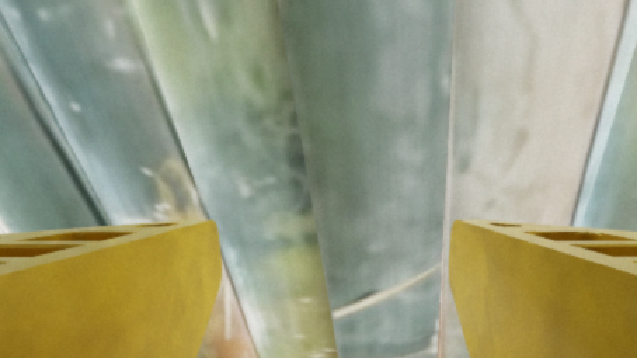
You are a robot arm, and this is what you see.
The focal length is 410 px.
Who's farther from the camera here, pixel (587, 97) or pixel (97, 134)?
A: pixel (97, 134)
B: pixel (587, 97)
A
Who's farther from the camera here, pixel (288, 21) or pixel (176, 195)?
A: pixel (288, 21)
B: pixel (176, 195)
B
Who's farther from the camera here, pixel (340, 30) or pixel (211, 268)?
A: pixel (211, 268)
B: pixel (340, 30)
B
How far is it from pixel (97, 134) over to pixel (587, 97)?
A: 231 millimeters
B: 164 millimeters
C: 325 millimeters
B
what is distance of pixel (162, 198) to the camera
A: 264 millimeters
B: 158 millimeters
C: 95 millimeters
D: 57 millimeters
B
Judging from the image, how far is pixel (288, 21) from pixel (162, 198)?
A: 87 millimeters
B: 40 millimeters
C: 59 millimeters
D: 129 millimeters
A
